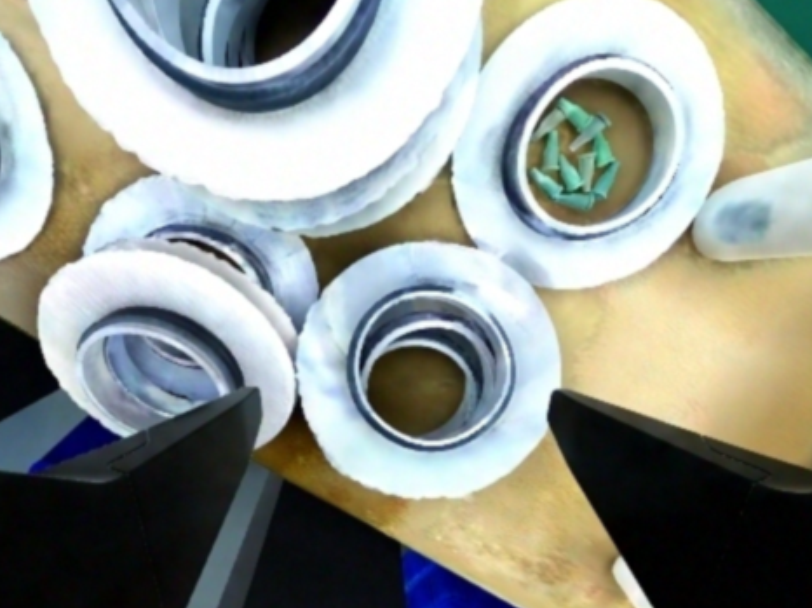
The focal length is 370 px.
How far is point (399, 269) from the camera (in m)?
0.16
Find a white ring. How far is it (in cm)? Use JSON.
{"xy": [77, 319], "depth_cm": 15.2}
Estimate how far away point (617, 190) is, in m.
0.16
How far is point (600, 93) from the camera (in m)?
0.15
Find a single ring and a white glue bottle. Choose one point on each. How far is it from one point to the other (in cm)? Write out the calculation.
Single ring: at (500, 223), depth ≈ 16.6 cm
White glue bottle: at (791, 218), depth ≈ 12.7 cm
Difference across the image ≈ 8.6 cm
Depth difference = 16.6 - 12.7 = 3.9 cm
Total distance = √(difference across the image² + depth difference²) = √(8.6² + 3.9²) = 9.4 cm
